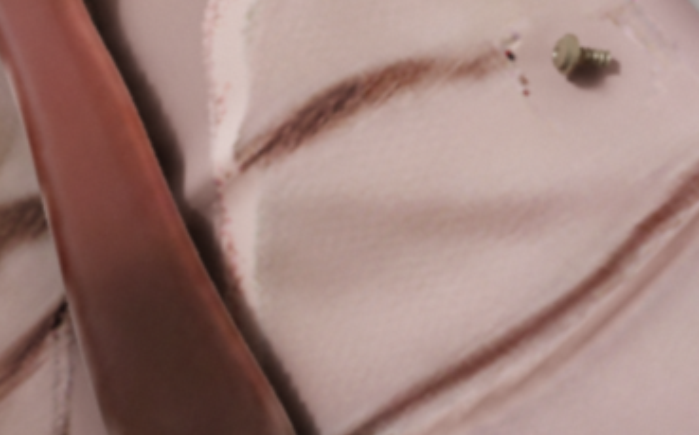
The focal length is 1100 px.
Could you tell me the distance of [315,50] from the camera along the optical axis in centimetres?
18.1

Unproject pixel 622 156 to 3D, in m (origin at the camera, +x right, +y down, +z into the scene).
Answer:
(0.043, -0.010, 0.179)

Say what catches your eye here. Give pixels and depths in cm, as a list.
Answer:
- small screw [569,48]: 17.4 cm

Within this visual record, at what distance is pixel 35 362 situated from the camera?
17.7 centimetres

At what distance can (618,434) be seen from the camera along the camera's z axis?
0.177 metres

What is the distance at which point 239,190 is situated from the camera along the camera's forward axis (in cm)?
17.9

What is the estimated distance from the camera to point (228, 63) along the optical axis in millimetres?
181

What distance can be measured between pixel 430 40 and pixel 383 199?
1.06 inches

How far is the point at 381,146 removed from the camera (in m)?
0.180

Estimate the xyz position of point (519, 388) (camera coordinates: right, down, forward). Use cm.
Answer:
(2.7, 2.7, 17.6)

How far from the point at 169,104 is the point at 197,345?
1.62 inches

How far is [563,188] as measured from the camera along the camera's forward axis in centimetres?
17.8

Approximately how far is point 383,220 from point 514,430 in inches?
1.54

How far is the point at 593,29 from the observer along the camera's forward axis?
180mm
